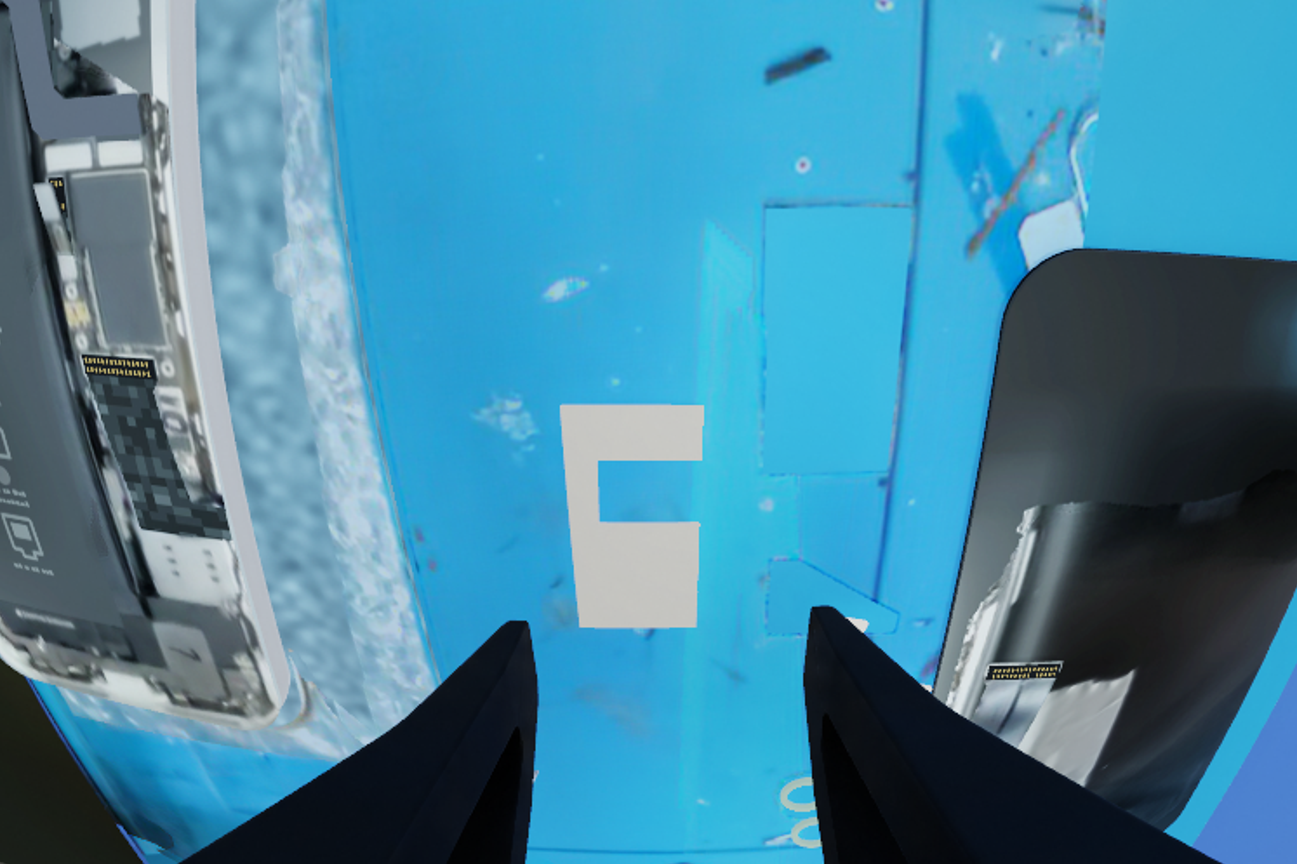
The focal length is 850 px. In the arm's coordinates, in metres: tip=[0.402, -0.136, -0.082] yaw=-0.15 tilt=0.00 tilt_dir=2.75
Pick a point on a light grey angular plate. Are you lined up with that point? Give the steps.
Light grey angular plate: at (640, 565)
Going straight down, the gripper lands at: (668, 588)
Error right in the picture ≈ -0.004 m
Error up in the picture ≈ 0.004 m
Picture right, in the arm's axes = (cos(yaw), sin(yaw)) = (cos(-0.15), sin(-0.15)) = (0.989, -0.149)
Picture up, in the arm's axes = (-sin(yaw), cos(yaw)) = (0.149, 0.989)
Move = error right · picture right + error up · picture up = -0.004 · (0.989, -0.149) + 0.004 · (0.149, 0.989) = (-0.003, 0.005) m
Goal = tip + move = (0.402, -0.136) + (-0.003, 0.005) = (0.399, -0.131) m
Distance to move = √((-0.003)² + 0.005²) = 0.006 m
Lined up (within 0.02 m)? 0.006 < 0.02, so yes
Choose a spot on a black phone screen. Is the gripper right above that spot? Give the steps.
Black phone screen: at (1203, 539)
Going straight down, the gripper lands at: (668, 588)
Error right in the picture ≈ 0.090 m
Error up in the picture ≈ 0.005 m
Picture right, in the arm's axes = (cos(yaw), sin(yaw)) = (cos(-0.15), sin(-0.15)) = (0.989, -0.149)
Picture up, in the arm's axes = (-sin(yaw), cos(yaw)) = (0.149, 0.989)
Move = error right · picture right + error up · picture up = 0.090 · (0.989, -0.149) + 0.005 · (0.149, 0.989) = (0.090, -0.008) m
Goal = tip + move = (0.402, -0.136) + (0.090, -0.008) = (0.492, -0.144) m
Distance to move = √(0.090² + (-0.008)²) = 0.090 m
Lined up (within 0.02 m)? 0.090 ≥ 0.02, so no
